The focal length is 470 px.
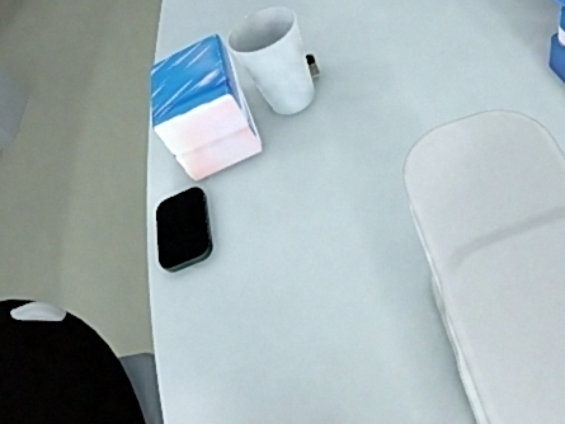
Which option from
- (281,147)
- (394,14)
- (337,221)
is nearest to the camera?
(337,221)

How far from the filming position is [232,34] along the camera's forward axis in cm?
55.2

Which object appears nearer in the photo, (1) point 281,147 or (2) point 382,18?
(1) point 281,147

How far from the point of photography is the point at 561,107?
46.7cm

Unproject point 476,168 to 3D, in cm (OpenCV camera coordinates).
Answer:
(10.7, -2.4, 24.3)

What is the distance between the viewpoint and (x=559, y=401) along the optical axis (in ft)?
0.55

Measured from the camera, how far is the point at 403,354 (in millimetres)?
406

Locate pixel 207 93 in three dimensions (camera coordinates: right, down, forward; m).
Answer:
(-0.087, -0.130, 0.513)

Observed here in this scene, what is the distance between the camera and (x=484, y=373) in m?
0.19

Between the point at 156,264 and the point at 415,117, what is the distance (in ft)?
1.19

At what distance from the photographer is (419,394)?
15.04 inches

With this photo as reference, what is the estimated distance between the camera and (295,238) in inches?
20.16

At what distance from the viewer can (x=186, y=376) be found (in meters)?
0.48

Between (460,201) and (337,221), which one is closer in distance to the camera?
(460,201)

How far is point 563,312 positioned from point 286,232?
357 mm

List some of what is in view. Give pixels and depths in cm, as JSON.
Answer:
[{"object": "white drink cup", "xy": [281, 75], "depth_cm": 54.6}, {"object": "white tabletop appliance", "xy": [552, 359], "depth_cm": 17.8}]

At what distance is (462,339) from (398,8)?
59.3 cm

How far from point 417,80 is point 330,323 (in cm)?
32.4
